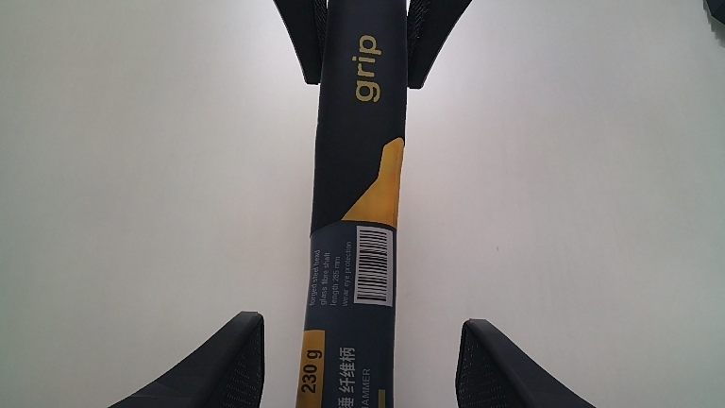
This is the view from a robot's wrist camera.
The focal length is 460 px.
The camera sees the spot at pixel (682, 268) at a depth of 9.6in.
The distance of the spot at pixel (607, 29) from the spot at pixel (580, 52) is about 1.3in.
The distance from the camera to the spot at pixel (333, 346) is 4.5in.
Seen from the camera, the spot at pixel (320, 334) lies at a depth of 4.6in.
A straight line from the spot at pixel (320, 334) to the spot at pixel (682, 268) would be 8.7in long.
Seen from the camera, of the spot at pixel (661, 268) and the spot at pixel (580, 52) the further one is the spot at pixel (580, 52).
